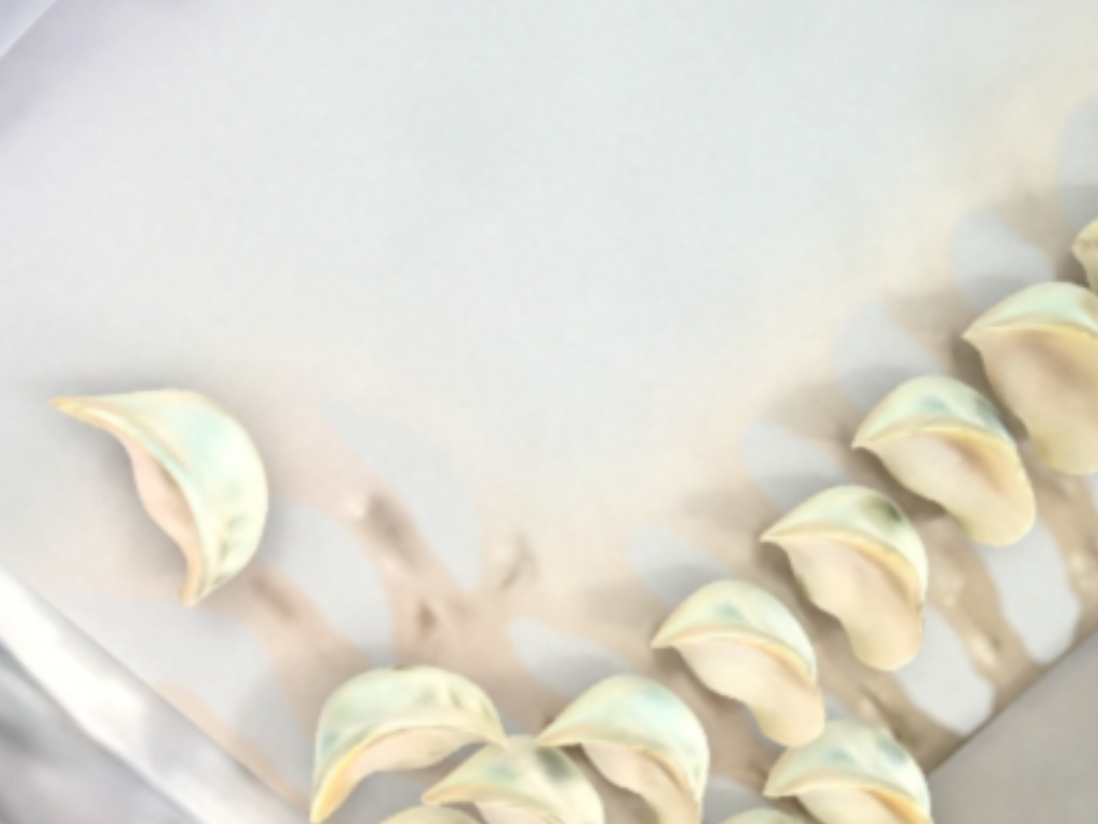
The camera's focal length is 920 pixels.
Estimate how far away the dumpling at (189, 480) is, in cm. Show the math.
True size ≈ 4.5 cm
Opposite edges: (134, 394), (245, 565)
Apparent size = √((245 - 134)² + (565 - 394)²) = 204 px
Depth = focal length · true size / apparent size = 920 · 4.5 / 204 = 20.3 cm
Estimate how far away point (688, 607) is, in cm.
23.0
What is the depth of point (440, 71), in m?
0.212
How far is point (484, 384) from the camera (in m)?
0.228
